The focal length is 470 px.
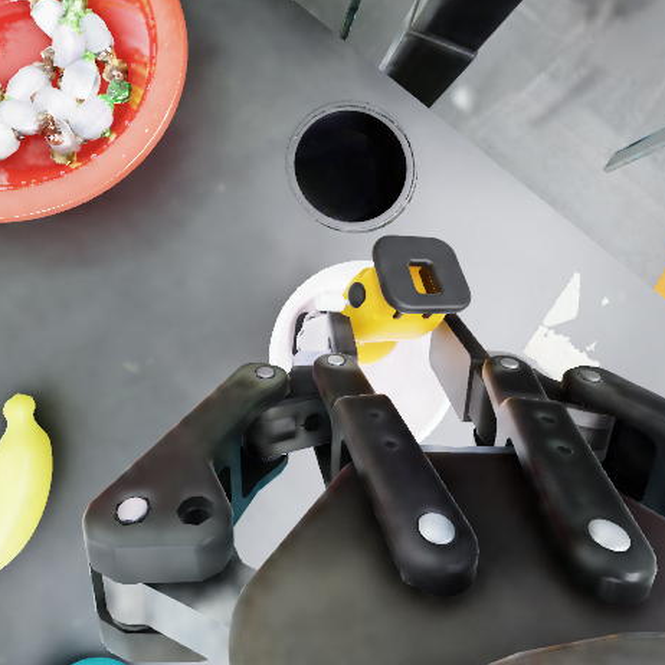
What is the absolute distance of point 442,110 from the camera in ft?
3.444

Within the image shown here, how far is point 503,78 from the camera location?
107.3 centimetres

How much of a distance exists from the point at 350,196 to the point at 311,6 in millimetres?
929

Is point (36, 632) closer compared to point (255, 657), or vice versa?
point (255, 657)

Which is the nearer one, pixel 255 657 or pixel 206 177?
pixel 255 657

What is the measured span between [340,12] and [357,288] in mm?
1108

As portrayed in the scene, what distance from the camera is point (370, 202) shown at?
0.320m

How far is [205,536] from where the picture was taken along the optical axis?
0.077 m

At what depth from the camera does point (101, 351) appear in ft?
0.861

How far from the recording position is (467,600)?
0.074m

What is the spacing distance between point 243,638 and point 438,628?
26 mm

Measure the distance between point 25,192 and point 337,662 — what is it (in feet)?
0.754

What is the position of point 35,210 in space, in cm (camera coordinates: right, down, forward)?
(-14.3, -5.9, 20.7)

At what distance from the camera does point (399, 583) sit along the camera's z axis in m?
0.075

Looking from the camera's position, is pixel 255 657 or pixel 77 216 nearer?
pixel 255 657

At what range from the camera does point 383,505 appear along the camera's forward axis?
0.263 feet

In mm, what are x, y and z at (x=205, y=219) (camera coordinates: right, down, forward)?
(-77, -70, 268)
